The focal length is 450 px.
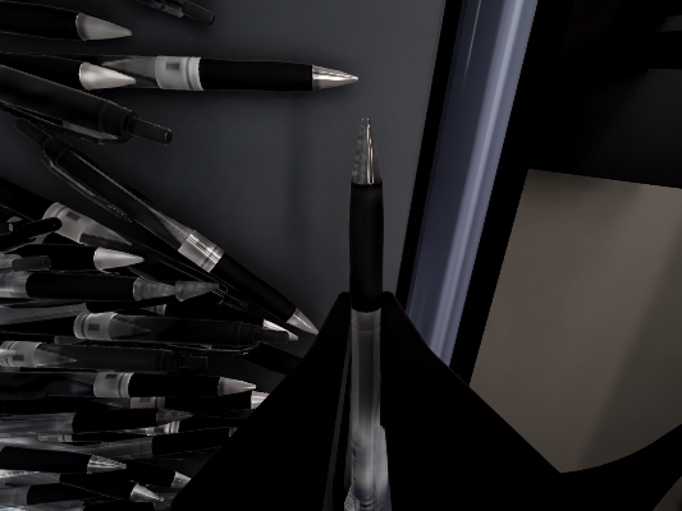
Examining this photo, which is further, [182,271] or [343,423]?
[182,271]

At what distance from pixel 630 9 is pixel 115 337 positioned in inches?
41.78

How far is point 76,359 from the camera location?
197 mm

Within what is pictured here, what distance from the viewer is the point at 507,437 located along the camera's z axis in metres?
0.07

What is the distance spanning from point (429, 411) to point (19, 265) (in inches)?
5.28

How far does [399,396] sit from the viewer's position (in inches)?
3.41

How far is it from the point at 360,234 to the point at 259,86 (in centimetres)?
7.9

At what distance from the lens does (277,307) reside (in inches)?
7.66

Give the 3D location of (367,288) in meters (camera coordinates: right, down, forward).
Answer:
(0.007, 0.009, 0.118)

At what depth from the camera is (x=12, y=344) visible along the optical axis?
20.0 centimetres

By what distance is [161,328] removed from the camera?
0.18m

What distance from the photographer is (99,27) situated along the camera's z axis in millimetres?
155

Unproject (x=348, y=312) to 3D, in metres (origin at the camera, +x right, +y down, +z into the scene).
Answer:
(0.002, 0.014, 0.110)

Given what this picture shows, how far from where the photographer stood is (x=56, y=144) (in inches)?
6.71

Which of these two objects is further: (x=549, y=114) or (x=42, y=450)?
(x=549, y=114)

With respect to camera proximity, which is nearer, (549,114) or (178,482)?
(178,482)

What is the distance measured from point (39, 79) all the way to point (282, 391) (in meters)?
0.12
